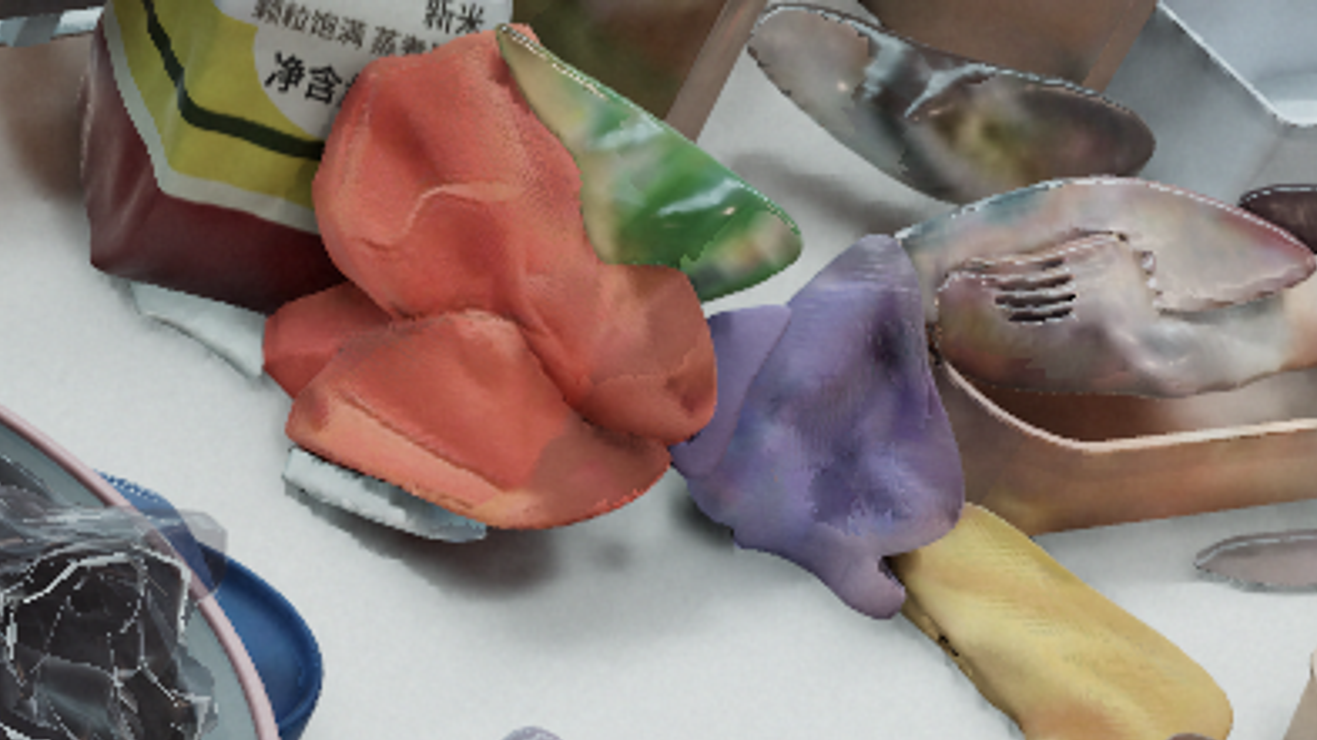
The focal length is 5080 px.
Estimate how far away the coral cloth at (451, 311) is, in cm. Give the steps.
True size ≈ 16.7 cm
Edge pixels: (325, 149), (608, 511)
Apparent size = √((608 − 325)² + (511 − 149)²) = 459 px
Depth = focal length × true size / apparent size = 5080 × 16.7 / 459 = 184.8 cm
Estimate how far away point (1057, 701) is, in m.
1.93
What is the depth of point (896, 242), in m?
1.95
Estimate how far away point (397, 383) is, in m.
1.81
